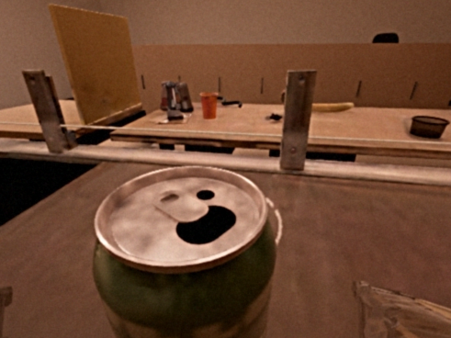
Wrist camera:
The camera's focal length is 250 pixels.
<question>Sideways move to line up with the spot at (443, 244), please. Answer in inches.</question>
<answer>Right 8.9in</answer>
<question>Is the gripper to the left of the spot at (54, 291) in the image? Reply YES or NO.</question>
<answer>NO</answer>
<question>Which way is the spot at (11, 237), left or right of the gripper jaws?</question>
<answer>Left</answer>
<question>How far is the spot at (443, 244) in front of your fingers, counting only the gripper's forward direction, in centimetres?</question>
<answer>15.2cm</answer>
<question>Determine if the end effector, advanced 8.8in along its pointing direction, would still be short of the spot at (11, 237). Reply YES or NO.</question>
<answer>NO</answer>
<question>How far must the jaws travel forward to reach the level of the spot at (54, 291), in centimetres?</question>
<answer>11.1cm</answer>
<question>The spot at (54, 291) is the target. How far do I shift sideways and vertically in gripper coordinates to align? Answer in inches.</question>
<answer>Left 4.8in and down 0.9in</answer>
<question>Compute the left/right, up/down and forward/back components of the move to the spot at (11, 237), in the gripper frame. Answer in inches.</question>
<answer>Left 8.1in, up 0.6in and forward 6.4in</answer>
